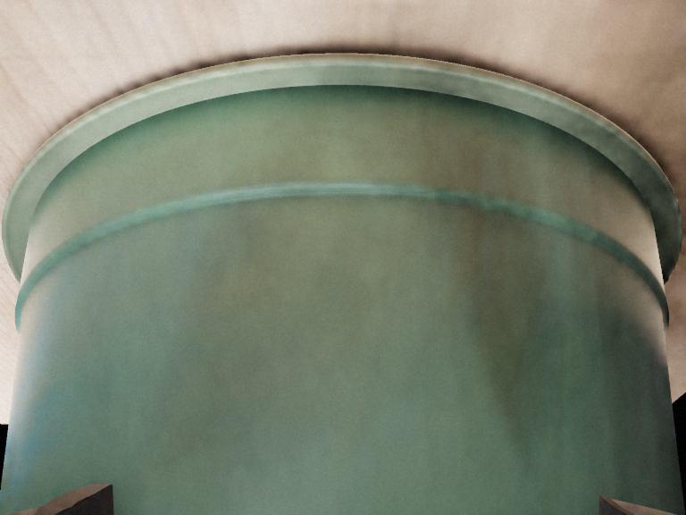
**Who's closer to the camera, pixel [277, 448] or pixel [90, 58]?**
Pixel [277, 448]

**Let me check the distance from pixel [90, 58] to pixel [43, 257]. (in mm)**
51 millimeters

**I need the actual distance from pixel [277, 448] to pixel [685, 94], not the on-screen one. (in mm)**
125 millimeters

